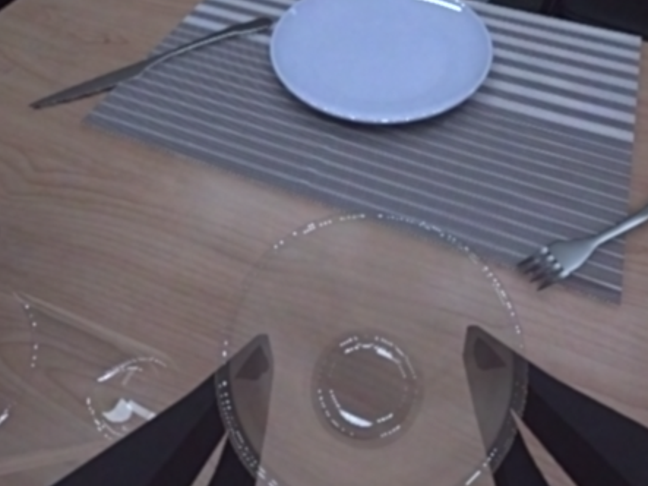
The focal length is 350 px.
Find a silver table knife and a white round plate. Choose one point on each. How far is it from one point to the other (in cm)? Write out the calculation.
Silver table knife: pixel (225, 32), depth ≈ 34.7 cm
White round plate: pixel (357, 41), depth ≈ 34.1 cm
Gap in the image plane ≈ 13.2 cm
Depth gap = 34.7 - 34.1 = 0.6 cm
Straight-line distance = sqrt(gap in the image plane^2 + depth gap^2) = sqrt(13.2^2 + 0.6^2) = 13.2 cm
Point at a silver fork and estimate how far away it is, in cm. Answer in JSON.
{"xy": [577, 252], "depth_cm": 24.3}
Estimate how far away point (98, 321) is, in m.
0.227
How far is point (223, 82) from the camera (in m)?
0.321
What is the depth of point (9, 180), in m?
0.275
